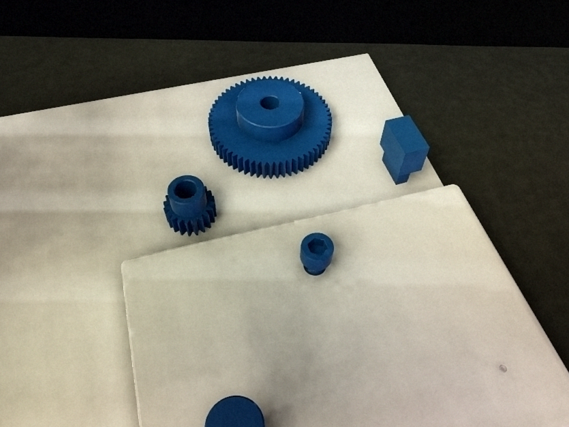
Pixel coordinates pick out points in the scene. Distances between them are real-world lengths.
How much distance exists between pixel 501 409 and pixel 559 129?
170mm

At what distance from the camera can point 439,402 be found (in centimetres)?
17.6

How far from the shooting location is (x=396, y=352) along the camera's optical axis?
0.610 ft

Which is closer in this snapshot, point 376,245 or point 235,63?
point 376,245

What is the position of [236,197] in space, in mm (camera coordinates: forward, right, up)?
(241, -22, 8)

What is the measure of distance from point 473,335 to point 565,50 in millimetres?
221

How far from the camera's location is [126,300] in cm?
19.6

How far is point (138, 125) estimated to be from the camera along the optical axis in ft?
0.87

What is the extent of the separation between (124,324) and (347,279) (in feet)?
0.30

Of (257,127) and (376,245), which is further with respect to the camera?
(257,127)

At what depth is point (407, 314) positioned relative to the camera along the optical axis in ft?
0.64

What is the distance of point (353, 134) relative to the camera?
26.5cm

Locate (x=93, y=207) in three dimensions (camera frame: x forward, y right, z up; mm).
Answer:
(237, -88, 3)

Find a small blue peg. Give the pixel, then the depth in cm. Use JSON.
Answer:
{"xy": [315, 252], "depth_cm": 19.7}

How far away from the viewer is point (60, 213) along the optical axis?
23.5 centimetres

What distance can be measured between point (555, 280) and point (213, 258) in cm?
15.0

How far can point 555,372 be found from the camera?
18.3 centimetres

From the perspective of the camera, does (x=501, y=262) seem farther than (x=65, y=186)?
No
